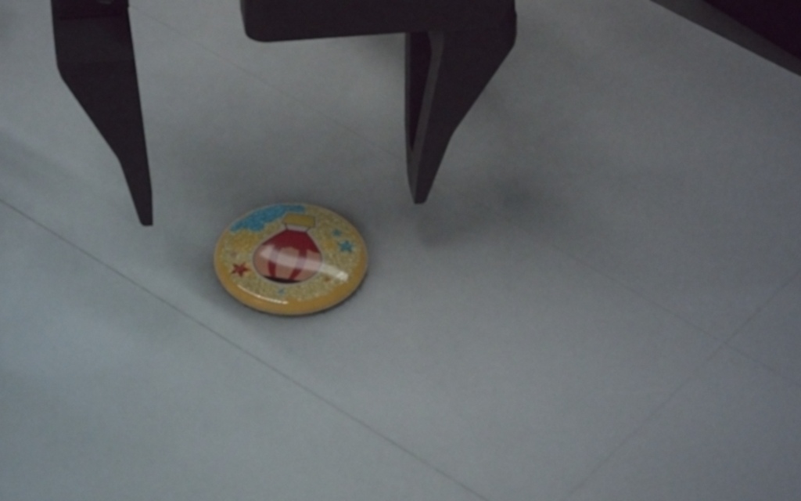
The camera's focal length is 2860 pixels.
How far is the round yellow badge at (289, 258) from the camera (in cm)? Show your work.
Actual size ≈ 4.4 cm
Opposite edges: (214, 258), (366, 258)
Size in pixels = 366 - 214 = 152 px
Distance from the camera = focal length × actual size / size in pixels = 2860 × 4.4 / 152 = 82.8 cm
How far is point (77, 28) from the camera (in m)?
0.749
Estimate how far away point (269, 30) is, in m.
0.738
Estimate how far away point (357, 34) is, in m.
0.743
